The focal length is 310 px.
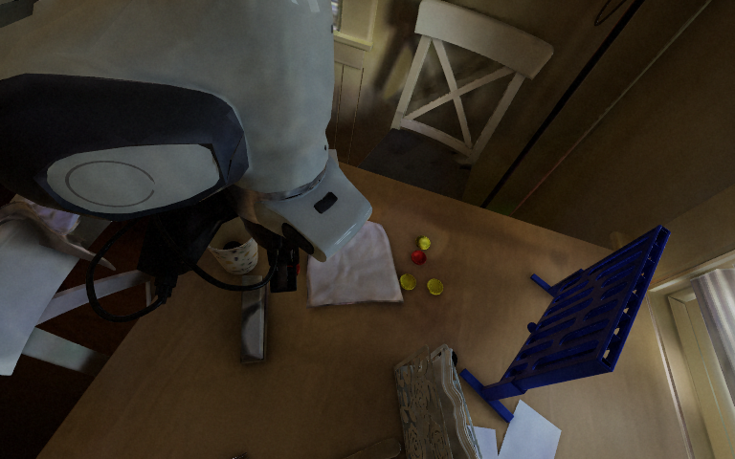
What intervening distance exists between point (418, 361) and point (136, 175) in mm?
370

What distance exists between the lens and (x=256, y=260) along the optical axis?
1.829 ft

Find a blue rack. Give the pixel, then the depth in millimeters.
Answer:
[573,320], 440 millimeters

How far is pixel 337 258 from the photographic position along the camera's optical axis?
1.910 feet

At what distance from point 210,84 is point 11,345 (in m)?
0.448

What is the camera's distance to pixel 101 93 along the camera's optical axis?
4.91 inches

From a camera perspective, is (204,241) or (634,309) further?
(634,309)

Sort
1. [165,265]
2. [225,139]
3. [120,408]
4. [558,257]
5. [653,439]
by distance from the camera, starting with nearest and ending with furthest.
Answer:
[225,139] → [165,265] → [120,408] → [653,439] → [558,257]

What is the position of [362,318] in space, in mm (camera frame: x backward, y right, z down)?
(-540, -9, 156)

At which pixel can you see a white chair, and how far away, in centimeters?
(423, 153), 115.8 centimeters

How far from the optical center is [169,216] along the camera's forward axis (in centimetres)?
24.9

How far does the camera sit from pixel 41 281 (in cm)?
39.5

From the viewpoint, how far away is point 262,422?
17.14 inches

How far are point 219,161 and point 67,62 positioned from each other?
64 millimetres

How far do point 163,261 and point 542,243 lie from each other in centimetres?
72.5

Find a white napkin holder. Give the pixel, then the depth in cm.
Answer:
(412,449), 41.7 cm

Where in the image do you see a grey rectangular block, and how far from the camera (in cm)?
(252, 323), 46.5 cm

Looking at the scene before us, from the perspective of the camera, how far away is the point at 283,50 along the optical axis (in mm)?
144

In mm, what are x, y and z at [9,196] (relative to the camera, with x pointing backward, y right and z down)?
(-1334, -1543, -142)

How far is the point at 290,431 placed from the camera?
43.4cm

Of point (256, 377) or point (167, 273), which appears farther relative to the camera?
point (256, 377)
